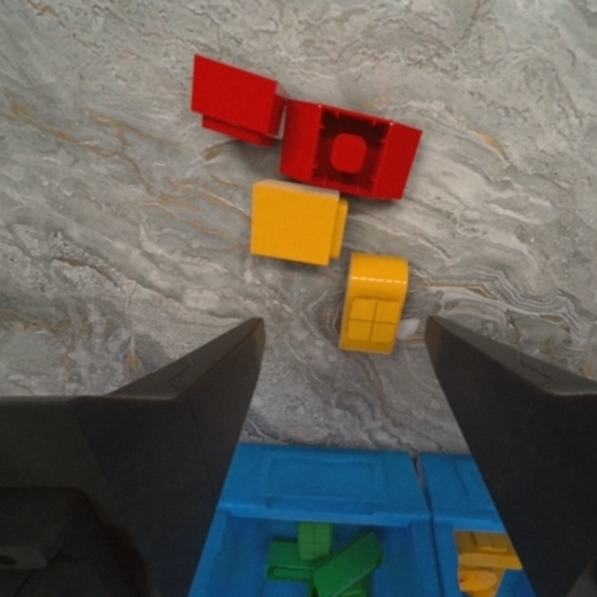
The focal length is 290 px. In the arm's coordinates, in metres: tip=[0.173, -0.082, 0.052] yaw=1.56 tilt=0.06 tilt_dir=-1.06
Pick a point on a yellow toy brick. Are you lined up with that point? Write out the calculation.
Yellow toy brick: at (283, 218)
Where the gripper would land: (343, 264)
Offset right in the picture ≈ -0.028 m
Offset up in the picture ≈ 0.034 m
Picture right, in the arm's axes = (cos(yaw), sin(yaw)) = (cos(1.56), sin(1.56)) = (0.011, 1.000)
Picture up, in the arm's axes = (-sin(yaw), cos(yaw)) = (-1.000, 0.011)
Move = offset right × picture right + offset up × picture up = -0.028 × (0.011, 1.000) + 0.034 × (-1.000, 0.011) = (-0.034, -0.028) m
Target = tip + move = (0.173, -0.082) + (-0.034, -0.028) = (0.139, -0.110) m
Distance to move = √((-0.034)² + (-0.028)²) = 0.044 m
Lined up (within 0.02 m)? 0.044 ≥ 0.02, so no
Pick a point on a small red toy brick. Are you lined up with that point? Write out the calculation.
Small red toy brick: at (230, 96)
Where the gripper would land: (343, 264)
Offset right in the picture ≈ -0.046 m
Offset up in the picture ≈ 0.080 m
Picture right, in the arm's axes = (cos(yaw), sin(yaw)) = (cos(1.56), sin(1.56)) = (0.011, 1.000)
Picture up, in the arm's axes = (-sin(yaw), cos(yaw)) = (-1.000, 0.011)
Move = offset right × picture right + offset up × picture up = -0.046 × (0.011, 1.000) + 0.080 × (-1.000, 0.011) = (-0.081, -0.045) m
Target = tip + move = (0.173, -0.082) + (-0.081, -0.045) = (0.092, -0.127) m
Distance to move = √((-0.081)² + (-0.045)²) = 0.093 m
Lined up (within 0.02 m)? 0.093 ≥ 0.02, so no
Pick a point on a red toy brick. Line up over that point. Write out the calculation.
Red toy brick: at (330, 136)
Where the gripper would land: (343, 264)
Offset right in the picture ≈ -0.008 m
Offset up in the picture ≈ 0.067 m
Picture right, in the arm's axes = (cos(yaw), sin(yaw)) = (cos(1.56), sin(1.56)) = (0.011, 1.000)
Picture up, in the arm's axes = (-sin(yaw), cos(yaw)) = (-1.000, 0.011)
Move = offset right × picture right + offset up × picture up = -0.008 × (0.011, 1.000) + 0.067 × (-1.000, 0.011) = (-0.067, -0.007) m
Target = tip + move = (0.173, -0.082) + (-0.067, -0.007) = (0.106, -0.089) m
Distance to move = √((-0.067)² + (-0.007)²) = 0.067 m
Lined up before the move (within 0.02 m)? 0.067 ≥ 0.02, so no
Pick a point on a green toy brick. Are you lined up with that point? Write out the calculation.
Green toy brick: at (346, 563)
Where the gripper would land: (343, 264)
Offset right in the picture ≈ 0.008 m
Offset up in the picture ≈ -0.268 m
Picture right, in the arm's axes = (cos(yaw), sin(yaw)) = (cos(1.56), sin(1.56)) = (0.011, 1.000)
Picture up, in the arm's axes = (-sin(yaw), cos(yaw)) = (-1.000, 0.011)
Move = offset right × picture right + offset up × picture up = 0.008 × (0.011, 1.000) + (-0.268) × (-1.000, 0.011) = (0.268, 0.005) m
Target = tip + move = (0.173, -0.082) + (0.268, 0.005) = (0.441, -0.077) m
Distance to move = √(0.268² + 0.005²) = 0.268 m
Lined up (within 0.02 m)? 0.268 ≥ 0.02, so no
